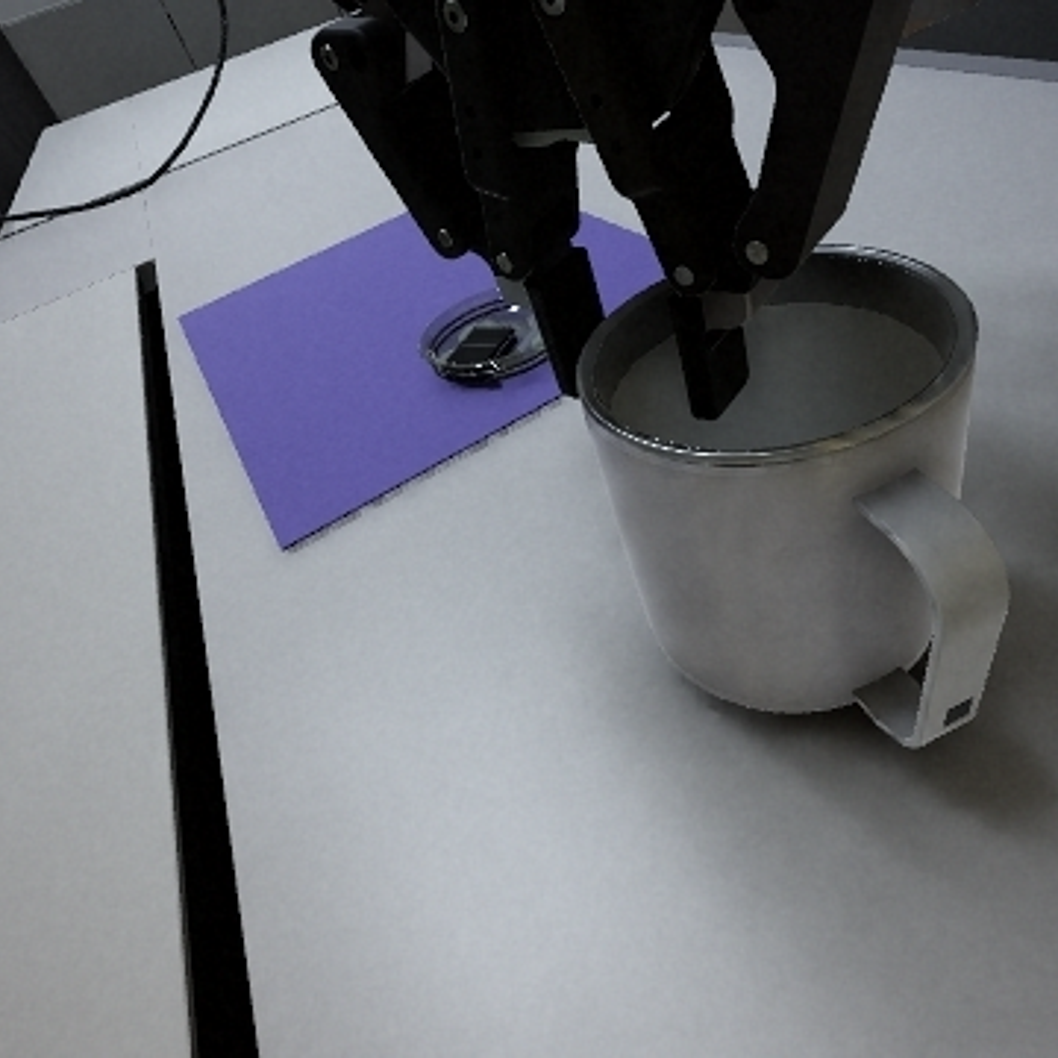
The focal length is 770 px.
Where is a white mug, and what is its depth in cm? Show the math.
Position in the image: (730, 518)
Edges: (617, 525), (960, 486)
Size in pixels = √((960 - 617)² + (525 - 486)²) = 345 px
True size ≈ 7.7 cm
Distance = focal length × true size / size in pixels = 770 × 7.7 / 345 = 17.2 cm
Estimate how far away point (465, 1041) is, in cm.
17.2
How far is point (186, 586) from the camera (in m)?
0.511
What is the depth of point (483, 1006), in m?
0.177
